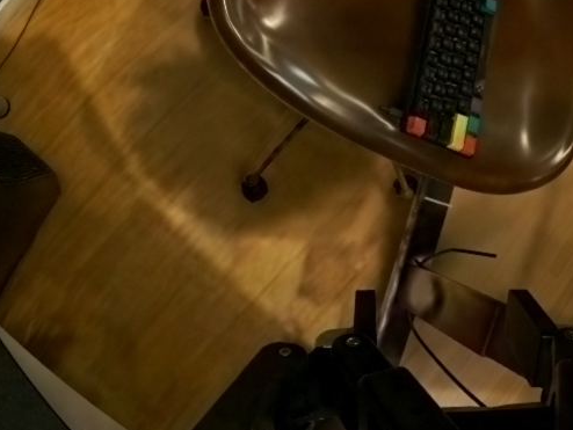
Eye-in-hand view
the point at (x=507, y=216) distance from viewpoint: 108.4 centimeters
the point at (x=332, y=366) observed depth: 11.5 centimeters
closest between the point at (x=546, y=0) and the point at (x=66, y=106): the point at (x=546, y=0)
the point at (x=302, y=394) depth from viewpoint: 11.1 centimeters
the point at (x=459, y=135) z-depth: 46.0 centimeters
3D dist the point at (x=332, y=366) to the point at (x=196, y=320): 86.1 centimeters
